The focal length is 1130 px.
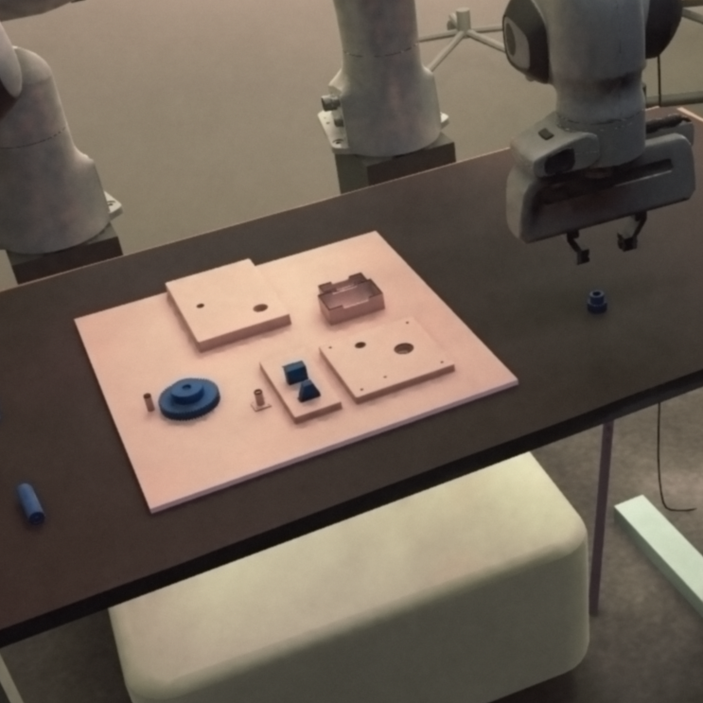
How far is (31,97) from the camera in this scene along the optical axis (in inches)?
56.77

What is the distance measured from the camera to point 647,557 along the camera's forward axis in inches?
81.15

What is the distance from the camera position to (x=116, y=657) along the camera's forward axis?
2050 millimetres

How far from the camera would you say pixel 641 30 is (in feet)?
3.414

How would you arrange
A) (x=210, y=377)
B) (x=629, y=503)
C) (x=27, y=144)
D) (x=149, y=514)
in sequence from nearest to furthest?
1. (x=149, y=514)
2. (x=210, y=377)
3. (x=27, y=144)
4. (x=629, y=503)

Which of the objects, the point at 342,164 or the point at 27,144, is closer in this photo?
the point at 27,144

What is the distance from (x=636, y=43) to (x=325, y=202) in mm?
593

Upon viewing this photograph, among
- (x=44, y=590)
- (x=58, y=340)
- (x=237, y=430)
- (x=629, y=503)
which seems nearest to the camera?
(x=44, y=590)

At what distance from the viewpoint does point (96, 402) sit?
1219mm

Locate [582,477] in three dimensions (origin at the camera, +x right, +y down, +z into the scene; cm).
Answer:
(47.2, 25.7, 227.5)

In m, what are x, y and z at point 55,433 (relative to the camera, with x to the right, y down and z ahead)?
(-0.301, 0.085, 1.182)

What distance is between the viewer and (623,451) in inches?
91.48

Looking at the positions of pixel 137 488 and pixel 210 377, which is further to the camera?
pixel 210 377

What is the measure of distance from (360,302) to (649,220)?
1.267 feet

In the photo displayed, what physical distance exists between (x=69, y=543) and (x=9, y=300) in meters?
0.488

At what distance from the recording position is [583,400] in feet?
3.633

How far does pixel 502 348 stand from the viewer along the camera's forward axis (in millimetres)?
1202

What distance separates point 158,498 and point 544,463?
139.8 centimetres

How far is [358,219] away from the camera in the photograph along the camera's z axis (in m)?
1.496

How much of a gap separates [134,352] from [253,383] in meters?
0.163

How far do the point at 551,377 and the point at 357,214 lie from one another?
459mm

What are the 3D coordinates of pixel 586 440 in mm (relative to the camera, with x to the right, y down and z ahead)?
(499, 189, 2372)

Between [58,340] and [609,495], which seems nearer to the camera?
[58,340]
